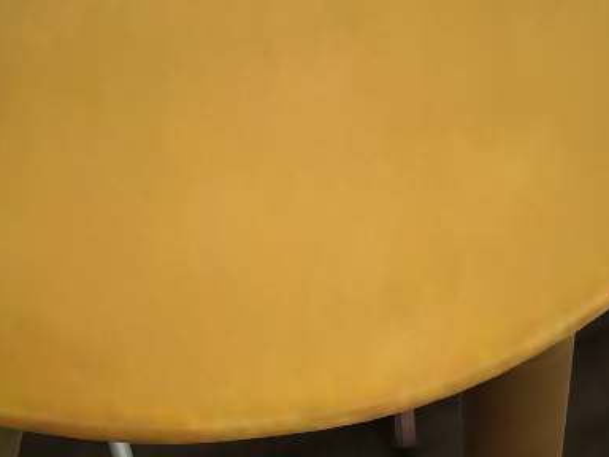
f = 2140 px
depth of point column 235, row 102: 65.4 centimeters.
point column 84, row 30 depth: 66.0 centimeters.
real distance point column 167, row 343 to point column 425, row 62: 12.5 centimeters.
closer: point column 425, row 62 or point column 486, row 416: Point column 425, row 62.
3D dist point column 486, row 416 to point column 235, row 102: 19.9 centimeters.
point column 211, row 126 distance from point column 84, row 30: 5.1 centimeters.
